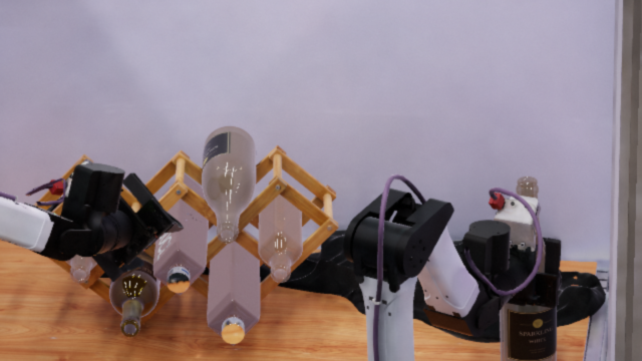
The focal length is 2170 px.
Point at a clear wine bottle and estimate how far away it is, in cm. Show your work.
Location: (232, 176)
Edge pixels: (201, 185), (255, 185)
Size in the image = 255 − 201 = 54 px
True size ≈ 8.2 cm
Distance = focal length × true size / size in the image = 2170 × 8.2 / 54 = 329.5 cm
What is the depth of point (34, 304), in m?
3.47
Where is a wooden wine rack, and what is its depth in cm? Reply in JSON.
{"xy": [315, 211], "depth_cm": 331.3}
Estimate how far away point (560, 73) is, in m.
3.44
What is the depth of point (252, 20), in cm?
349.5
